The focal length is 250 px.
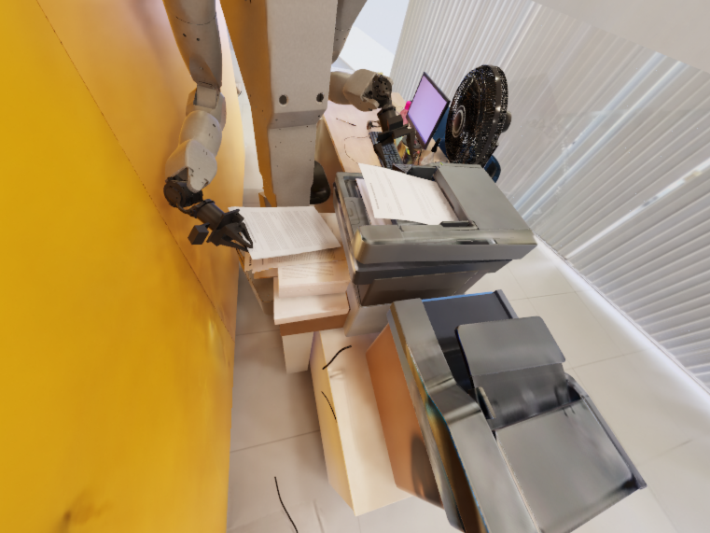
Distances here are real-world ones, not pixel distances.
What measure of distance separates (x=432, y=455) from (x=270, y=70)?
984 millimetres

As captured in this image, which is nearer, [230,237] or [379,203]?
[379,203]

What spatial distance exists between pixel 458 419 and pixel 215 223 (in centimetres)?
69.4

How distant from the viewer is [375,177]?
66.0 cm

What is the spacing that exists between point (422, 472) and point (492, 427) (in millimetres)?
225

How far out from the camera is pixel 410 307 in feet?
2.04

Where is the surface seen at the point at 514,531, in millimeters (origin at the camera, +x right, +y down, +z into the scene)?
(242, 402, 375)

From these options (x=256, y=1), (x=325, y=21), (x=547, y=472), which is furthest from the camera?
(x=325, y=21)

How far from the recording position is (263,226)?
745 mm

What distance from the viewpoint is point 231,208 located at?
0.74 m

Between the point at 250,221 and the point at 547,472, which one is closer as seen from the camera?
the point at 547,472

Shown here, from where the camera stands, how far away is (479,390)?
477mm

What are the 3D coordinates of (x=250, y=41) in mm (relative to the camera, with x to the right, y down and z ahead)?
(-285, -614, 679)

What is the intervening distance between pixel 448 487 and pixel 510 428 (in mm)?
160

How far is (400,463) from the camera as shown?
2.273ft

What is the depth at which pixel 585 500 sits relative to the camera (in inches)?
16.20

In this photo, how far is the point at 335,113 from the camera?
188.9 centimetres
